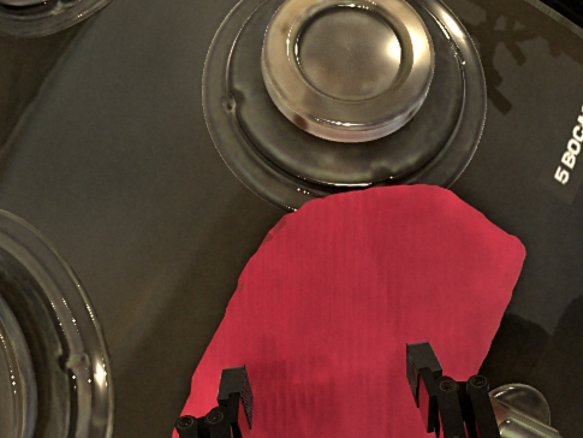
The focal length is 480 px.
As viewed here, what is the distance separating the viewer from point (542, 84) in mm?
234

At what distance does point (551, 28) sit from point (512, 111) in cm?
6.4

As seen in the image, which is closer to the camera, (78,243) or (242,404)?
(242,404)

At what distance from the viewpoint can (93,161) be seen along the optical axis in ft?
0.787

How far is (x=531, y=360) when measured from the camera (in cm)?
21.6

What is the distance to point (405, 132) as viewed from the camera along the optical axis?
0.223m

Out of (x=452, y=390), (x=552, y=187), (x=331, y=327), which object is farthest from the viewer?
(x=552, y=187)

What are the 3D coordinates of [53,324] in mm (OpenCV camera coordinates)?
(-120, 54, 219)

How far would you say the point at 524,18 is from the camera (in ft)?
0.786

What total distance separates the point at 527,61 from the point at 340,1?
113 millimetres

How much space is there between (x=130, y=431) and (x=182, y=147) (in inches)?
5.87

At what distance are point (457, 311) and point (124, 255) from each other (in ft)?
0.535

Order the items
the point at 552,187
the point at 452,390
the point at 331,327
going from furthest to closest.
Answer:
1. the point at 552,187
2. the point at 331,327
3. the point at 452,390

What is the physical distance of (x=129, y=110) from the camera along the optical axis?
0.796 ft

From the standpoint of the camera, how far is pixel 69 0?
248 millimetres

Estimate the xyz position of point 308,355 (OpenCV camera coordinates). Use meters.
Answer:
(0.008, 0.059, 0.201)

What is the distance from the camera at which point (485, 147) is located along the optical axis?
0.758ft

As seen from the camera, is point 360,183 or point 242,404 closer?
point 242,404

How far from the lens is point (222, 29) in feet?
0.794

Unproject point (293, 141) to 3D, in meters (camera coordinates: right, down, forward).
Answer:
(0.001, -0.037, 0.225)

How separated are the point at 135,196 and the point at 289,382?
0.119 metres

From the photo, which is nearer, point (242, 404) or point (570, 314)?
point (242, 404)
